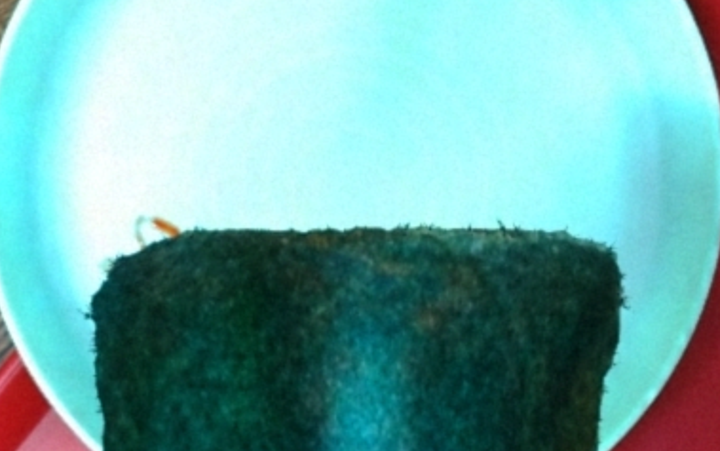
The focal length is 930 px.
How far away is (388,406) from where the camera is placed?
0.318 feet

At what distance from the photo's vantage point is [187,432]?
92 millimetres

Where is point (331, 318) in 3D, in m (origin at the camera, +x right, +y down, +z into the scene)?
(-0.003, 0.010, 0.095)

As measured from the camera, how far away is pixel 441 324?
9.7cm

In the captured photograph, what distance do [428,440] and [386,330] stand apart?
0.042 feet

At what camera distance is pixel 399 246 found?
9.5cm

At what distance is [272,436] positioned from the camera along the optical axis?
9.5 centimetres

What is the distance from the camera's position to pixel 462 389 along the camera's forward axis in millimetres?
99

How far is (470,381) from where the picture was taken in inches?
3.90

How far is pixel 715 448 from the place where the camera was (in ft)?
0.830

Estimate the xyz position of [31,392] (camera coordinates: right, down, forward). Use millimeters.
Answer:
(-91, 47, 252)

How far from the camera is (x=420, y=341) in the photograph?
0.317 feet

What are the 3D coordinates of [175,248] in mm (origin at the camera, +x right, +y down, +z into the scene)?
(-19, 2, 92)
